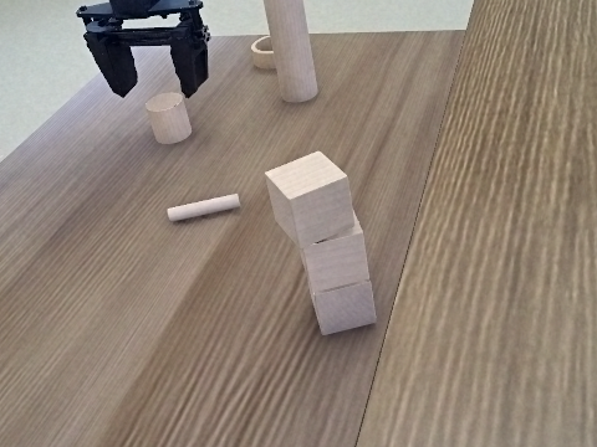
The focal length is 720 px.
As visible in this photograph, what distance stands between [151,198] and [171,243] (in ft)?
0.20

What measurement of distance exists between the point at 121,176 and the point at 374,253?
21.7 centimetres

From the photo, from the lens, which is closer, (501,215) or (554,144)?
(501,215)

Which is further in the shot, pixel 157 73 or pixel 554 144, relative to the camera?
pixel 157 73

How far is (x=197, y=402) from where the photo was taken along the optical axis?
352 millimetres

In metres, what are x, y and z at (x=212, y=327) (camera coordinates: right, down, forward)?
(-0.047, 0.056, 0.393)

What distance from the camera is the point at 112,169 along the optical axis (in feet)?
1.79

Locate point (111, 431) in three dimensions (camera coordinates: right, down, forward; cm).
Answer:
(-9.0, 10.0, 34.6)

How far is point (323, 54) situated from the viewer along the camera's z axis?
2.127 feet

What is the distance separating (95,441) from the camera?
34.3cm

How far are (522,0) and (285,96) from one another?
0.27m

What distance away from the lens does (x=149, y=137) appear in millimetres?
577

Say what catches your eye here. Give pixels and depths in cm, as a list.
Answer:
- wooden cylinder (172, 123): 55.1 cm
- small thin white stick (195, 209): 47.2 cm
- long cylinder (295, 88): 57.4 cm
- wooden cube (333, 307): 36.3 cm

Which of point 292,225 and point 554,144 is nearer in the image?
point 554,144

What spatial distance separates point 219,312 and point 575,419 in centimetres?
26.5

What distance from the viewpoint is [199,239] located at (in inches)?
18.03

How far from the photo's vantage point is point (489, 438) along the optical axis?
15.7 cm

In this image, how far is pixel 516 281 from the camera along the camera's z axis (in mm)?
194
